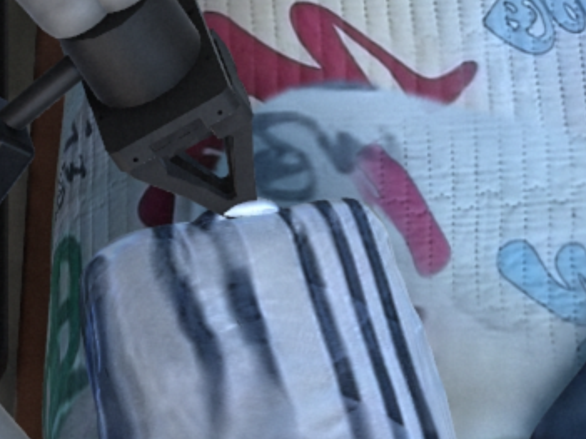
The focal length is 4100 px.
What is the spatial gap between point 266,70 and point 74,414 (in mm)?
206

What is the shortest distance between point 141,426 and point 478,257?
9.59 inches

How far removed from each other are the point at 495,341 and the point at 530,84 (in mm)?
145

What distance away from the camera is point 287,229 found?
6.489ft

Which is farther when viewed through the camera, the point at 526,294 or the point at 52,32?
the point at 526,294

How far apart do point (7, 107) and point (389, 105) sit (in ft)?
0.902

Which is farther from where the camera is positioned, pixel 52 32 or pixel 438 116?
pixel 438 116

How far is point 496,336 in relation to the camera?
6.827 ft

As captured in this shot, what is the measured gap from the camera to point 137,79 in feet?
6.252

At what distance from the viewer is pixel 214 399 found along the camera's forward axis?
1925 millimetres

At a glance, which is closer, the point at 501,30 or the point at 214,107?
the point at 214,107

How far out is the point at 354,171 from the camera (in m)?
2.120

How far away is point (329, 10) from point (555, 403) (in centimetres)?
25.8

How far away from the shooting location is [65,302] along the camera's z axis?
7.052 ft

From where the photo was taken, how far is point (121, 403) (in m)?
1.950

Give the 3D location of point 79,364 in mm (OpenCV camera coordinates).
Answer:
(-111, 75, 2123)

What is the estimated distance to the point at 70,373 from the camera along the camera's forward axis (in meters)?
2.129

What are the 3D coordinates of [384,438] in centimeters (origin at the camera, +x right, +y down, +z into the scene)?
(4.3, 10.2, 191.3)

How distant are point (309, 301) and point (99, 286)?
106 mm

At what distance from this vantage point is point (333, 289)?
1.960 m

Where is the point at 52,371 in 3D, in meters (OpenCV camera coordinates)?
(-0.126, 0.080, 2.159)
